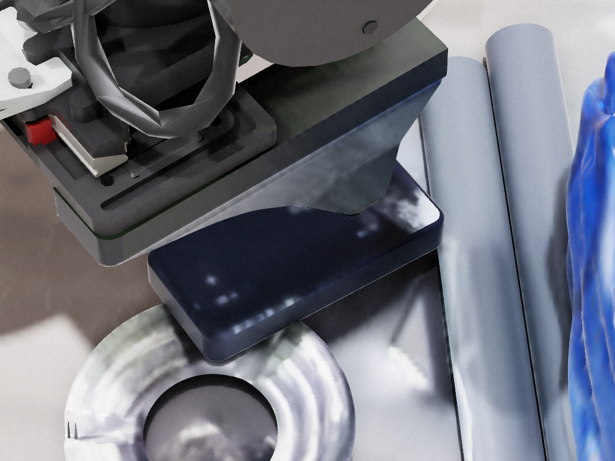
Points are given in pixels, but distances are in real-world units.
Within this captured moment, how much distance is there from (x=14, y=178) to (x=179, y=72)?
0.228 metres

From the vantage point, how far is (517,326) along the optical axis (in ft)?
2.090

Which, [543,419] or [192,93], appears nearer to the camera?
[192,93]

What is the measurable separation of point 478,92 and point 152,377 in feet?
0.485

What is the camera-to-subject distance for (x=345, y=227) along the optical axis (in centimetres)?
63.8

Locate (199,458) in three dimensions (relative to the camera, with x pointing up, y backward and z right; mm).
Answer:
(-69, -631, -33)

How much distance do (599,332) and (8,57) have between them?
181 millimetres

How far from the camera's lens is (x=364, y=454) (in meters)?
0.638

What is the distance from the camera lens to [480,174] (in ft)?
2.177

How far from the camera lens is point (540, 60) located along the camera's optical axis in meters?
0.688

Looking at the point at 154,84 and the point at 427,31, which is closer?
the point at 154,84

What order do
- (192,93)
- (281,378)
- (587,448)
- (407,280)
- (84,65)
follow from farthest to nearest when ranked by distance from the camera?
(407,280) → (281,378) → (587,448) → (192,93) → (84,65)

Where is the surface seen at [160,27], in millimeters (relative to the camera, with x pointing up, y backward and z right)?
(47, -484, -34)

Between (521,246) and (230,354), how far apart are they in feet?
0.333

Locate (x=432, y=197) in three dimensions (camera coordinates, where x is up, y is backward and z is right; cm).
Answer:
(1.1, -67.1, 4.0)

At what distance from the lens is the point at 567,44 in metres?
0.721

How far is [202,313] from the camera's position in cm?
61.8

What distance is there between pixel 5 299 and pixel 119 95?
228mm

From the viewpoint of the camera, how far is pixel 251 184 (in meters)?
0.494

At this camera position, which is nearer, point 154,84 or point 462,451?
point 154,84

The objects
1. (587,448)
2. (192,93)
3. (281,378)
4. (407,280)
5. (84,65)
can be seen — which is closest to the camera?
(84,65)

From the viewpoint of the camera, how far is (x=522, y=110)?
677 mm

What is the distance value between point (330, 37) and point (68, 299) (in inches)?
11.41
